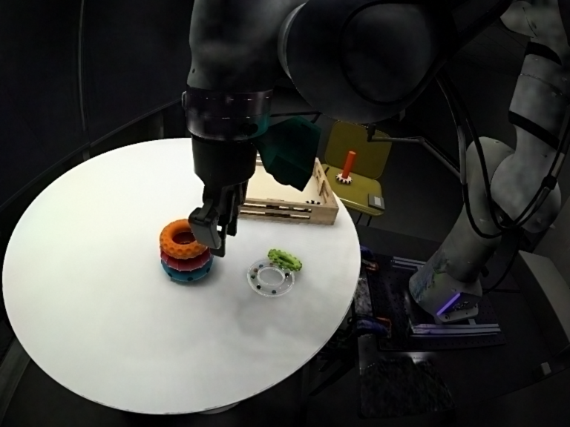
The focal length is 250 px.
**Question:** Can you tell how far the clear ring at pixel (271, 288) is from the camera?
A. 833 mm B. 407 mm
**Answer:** B.

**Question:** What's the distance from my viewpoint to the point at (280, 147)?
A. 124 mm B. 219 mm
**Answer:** B.

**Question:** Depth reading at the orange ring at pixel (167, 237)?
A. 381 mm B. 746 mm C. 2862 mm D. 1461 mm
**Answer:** A.

